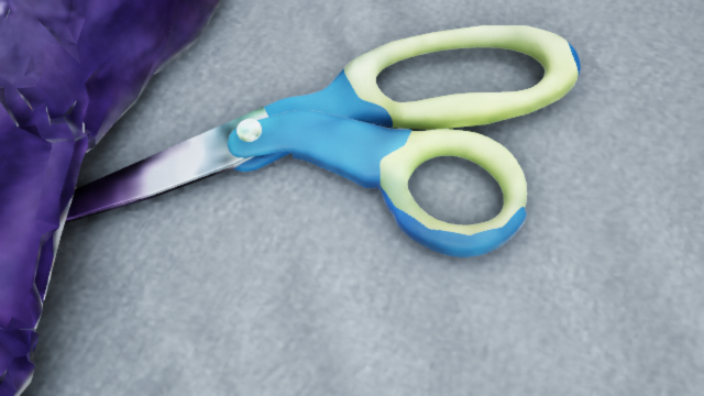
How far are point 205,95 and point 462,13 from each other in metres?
0.10

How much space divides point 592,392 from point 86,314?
160 millimetres

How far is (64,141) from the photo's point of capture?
0.19 meters

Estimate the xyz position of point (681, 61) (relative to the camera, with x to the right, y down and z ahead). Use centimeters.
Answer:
(12.1, -5.0, 23.5)

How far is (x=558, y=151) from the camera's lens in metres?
0.22

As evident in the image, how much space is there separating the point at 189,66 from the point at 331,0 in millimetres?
63

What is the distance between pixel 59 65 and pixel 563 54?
0.550 ft

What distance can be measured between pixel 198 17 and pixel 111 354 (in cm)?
12.8

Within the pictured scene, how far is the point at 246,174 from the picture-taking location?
0.749 feet

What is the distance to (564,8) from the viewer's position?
250 millimetres

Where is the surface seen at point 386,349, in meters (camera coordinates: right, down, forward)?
(0.011, 0.047, 0.198)

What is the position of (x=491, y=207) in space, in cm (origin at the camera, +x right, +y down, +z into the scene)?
(4.7, 0.3, 21.5)

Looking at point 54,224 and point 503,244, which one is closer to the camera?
point 54,224

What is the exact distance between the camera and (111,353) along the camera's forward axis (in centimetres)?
20.3

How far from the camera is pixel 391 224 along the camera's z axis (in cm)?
21.5

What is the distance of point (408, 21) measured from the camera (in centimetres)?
25.3

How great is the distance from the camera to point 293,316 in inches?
8.04

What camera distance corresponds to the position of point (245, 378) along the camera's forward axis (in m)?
0.20

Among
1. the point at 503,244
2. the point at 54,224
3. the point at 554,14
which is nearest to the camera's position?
the point at 54,224

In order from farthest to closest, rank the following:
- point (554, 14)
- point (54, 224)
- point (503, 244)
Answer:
point (554, 14), point (503, 244), point (54, 224)

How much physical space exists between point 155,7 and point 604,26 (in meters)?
0.17

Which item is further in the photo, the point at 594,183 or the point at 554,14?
the point at 554,14
